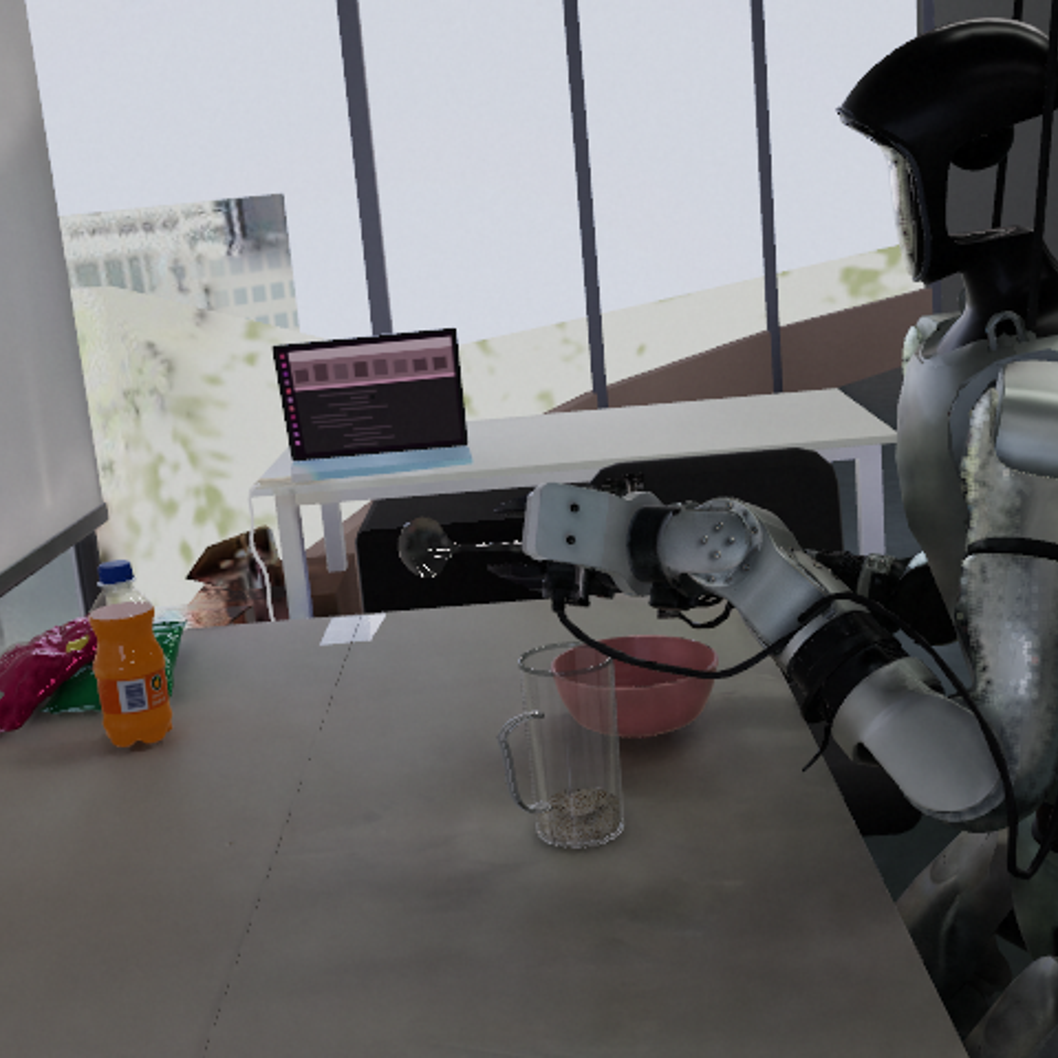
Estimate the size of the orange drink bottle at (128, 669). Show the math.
True size ≈ 13.5 cm
Edge pixels: (118, 584), (138, 740)
Apparent size = √((138 - 118)² + (740 - 584)²) = 157 px
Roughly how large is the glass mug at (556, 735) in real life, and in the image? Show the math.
True size ≈ 13.7 cm
Edge pixels: (551, 644), (564, 845)
Apparent size = √((564 - 551)² + (845 - 644)²) = 201 px
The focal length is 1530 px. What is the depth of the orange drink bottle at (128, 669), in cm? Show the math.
Distance from the camera = focal length × true size / apparent size = 1530 × 13.5 / 157 = 131.6 cm
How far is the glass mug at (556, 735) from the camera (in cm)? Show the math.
Distance from the camera = focal length × true size / apparent size = 1530 × 13.7 / 201 = 104.3 cm
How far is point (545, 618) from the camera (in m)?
1.574
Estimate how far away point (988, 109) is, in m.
0.904
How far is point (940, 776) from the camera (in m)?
0.807
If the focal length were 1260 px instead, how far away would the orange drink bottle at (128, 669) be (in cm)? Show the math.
Distance from the camera = focal length × true size / apparent size = 1260 × 13.5 / 157 = 108.3 cm
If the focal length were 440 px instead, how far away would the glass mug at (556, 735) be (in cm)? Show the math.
Distance from the camera = focal length × true size / apparent size = 440 × 13.7 / 201 = 30.0 cm
